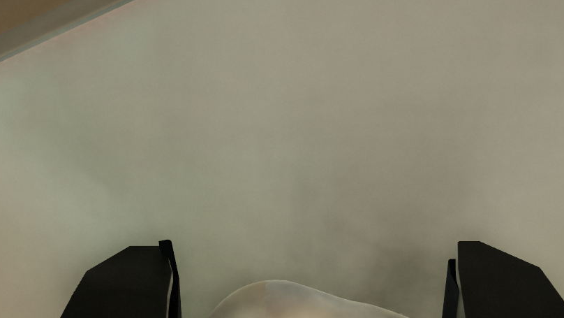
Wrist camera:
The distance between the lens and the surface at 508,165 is 15.4 cm.
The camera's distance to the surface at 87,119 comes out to 15.1 cm.
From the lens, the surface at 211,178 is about 15.6 cm away.
